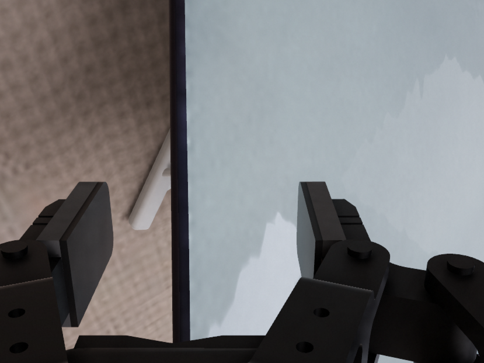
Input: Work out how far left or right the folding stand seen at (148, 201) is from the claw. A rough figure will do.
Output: left 4 centimetres
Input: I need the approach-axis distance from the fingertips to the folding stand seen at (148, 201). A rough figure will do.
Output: 16 centimetres
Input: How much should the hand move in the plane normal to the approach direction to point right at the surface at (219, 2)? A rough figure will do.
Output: right 0 centimetres, then up 5 centimetres
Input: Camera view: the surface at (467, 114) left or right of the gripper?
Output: right
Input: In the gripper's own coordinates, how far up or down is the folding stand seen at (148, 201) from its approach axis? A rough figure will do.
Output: down 6 centimetres
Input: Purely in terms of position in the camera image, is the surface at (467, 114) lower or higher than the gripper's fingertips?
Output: higher
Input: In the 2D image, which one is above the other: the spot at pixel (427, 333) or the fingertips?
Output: the fingertips
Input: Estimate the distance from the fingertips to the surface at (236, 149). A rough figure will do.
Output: 5 centimetres
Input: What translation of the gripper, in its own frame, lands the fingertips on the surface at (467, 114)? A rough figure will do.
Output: right 14 centimetres, then down 2 centimetres, then forward 18 centimetres
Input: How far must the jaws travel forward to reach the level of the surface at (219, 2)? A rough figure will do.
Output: 7 centimetres
